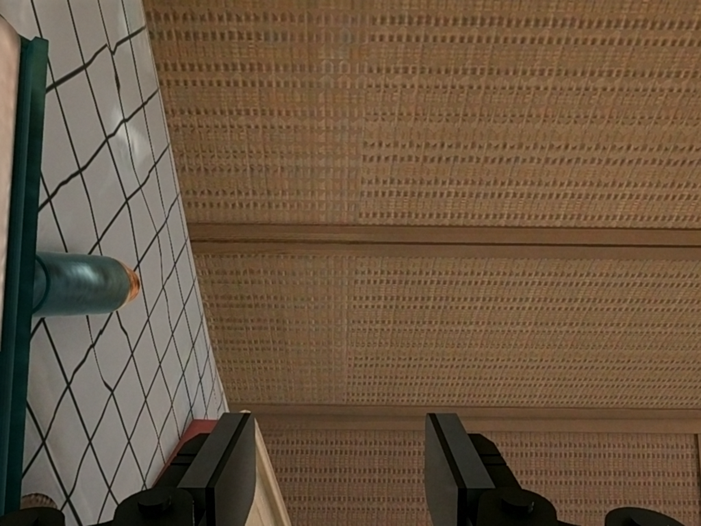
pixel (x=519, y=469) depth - 127.4 cm
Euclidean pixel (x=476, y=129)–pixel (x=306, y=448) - 83.4 cm
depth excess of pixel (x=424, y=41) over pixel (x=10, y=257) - 52.2 cm
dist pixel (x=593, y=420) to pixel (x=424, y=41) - 98.2 cm
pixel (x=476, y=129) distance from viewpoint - 78.7 cm
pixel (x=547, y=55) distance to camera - 71.8 cm
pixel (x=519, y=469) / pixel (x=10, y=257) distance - 128.8 cm
